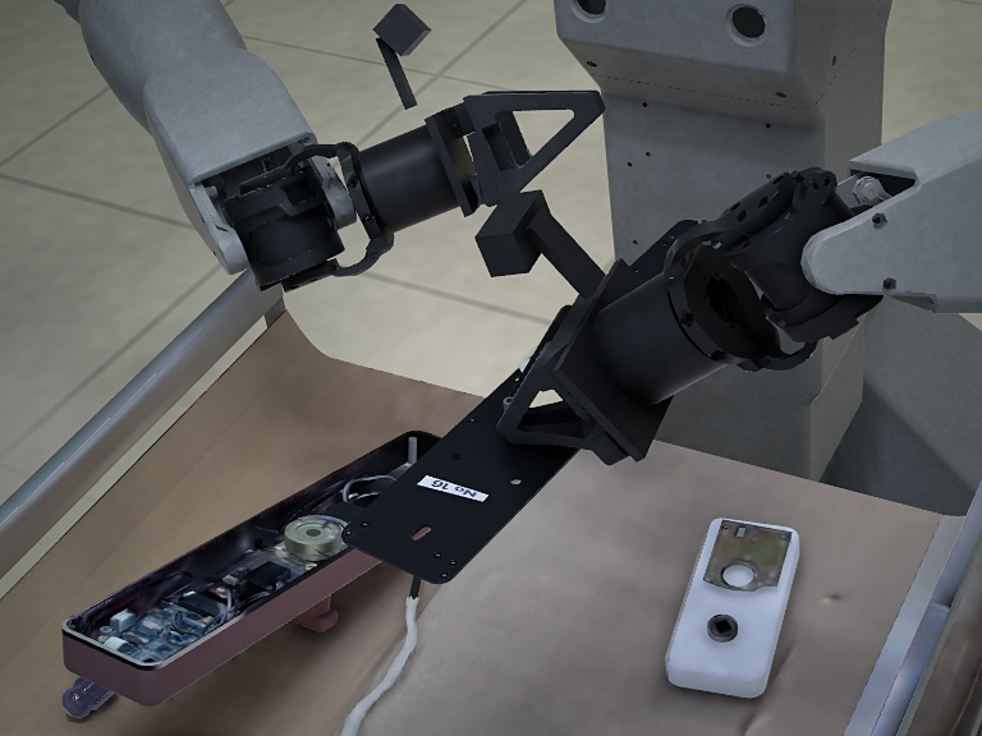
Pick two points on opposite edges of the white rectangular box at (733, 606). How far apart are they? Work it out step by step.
True span ≈ 6.7 cm
Edge pixels: (685, 594), (783, 619)
Span in the image = √((783 − 685)² + (619 − 594)²) = 101 px
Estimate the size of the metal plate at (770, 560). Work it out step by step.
True span ≈ 4.9 cm
Edge pixels: (713, 547), (782, 566)
Span in the image = √((782 − 713)² + (566 − 547)²) = 72 px
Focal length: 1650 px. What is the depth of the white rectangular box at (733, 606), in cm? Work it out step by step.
Depth = focal length × true span ÷ span in the image = 1650 × 6.7 ÷ 101 = 109.5 cm
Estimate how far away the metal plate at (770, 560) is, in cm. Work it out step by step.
Depth = focal length × true span ÷ span in the image = 1650 × 4.9 ÷ 72 = 112.3 cm
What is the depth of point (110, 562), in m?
1.213
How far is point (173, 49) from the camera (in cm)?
116.2
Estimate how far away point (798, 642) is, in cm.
110.1
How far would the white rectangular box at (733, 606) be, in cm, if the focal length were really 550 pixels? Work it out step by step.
Depth = focal length × true span ÷ span in the image = 550 × 6.7 ÷ 101 = 36.5 cm
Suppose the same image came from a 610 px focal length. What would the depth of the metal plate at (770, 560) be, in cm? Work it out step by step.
Depth = focal length × true span ÷ span in the image = 610 × 4.9 ÷ 72 = 41.5 cm
